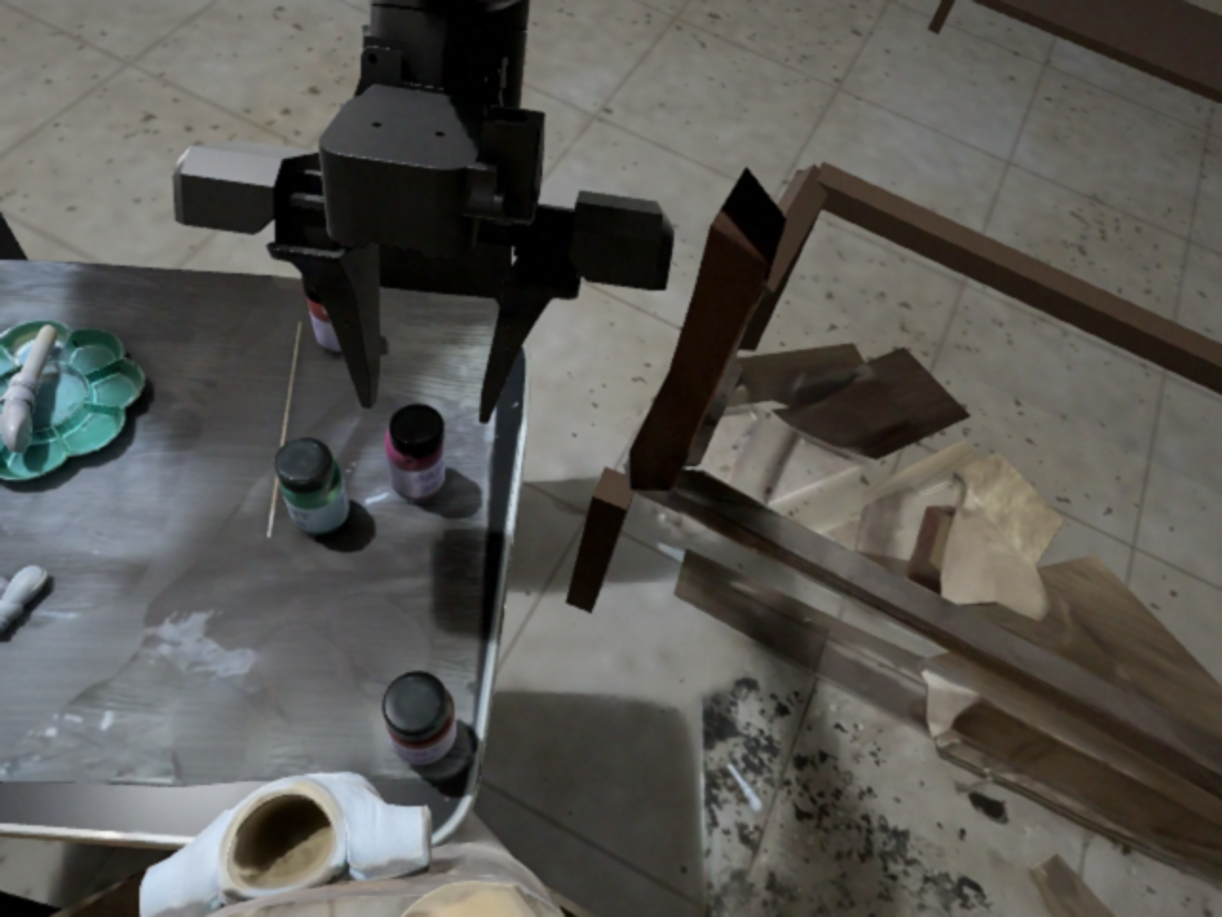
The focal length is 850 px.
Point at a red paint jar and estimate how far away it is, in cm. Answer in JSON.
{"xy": [432, 747], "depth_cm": 43.3}
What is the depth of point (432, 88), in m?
0.29
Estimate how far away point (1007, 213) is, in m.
1.85
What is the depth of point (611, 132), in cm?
181.0
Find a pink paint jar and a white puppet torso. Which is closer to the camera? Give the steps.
Pink paint jar: at (415, 486), depth ≈ 53.1 cm
White puppet torso: at (338, 830), depth ≈ 33.7 cm
Compare the depths: 33.7 < 53.1
Closer to the camera: white puppet torso
